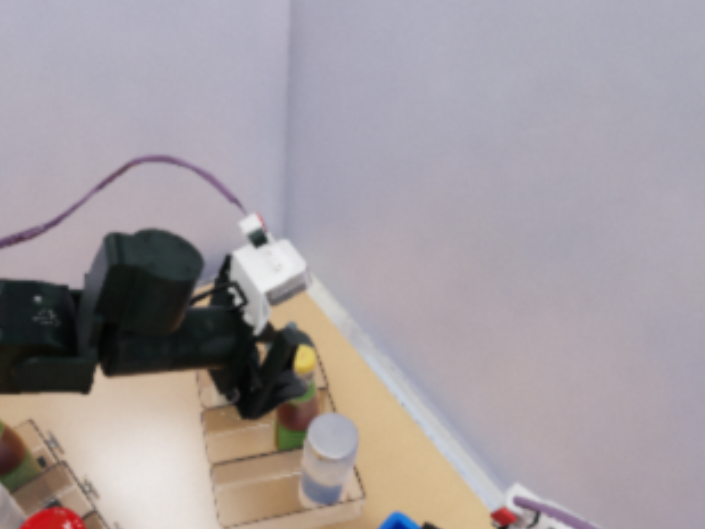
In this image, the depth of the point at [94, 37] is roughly 0.671 m.
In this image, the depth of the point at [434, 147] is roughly 0.654 m.
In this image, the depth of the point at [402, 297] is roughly 0.794 m.
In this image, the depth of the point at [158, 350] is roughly 0.429 m.
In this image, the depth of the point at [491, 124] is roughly 0.581 m.
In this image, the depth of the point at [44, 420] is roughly 0.704 m.
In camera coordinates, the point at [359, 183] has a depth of 0.796 m.
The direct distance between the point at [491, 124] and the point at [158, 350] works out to 0.379 m.
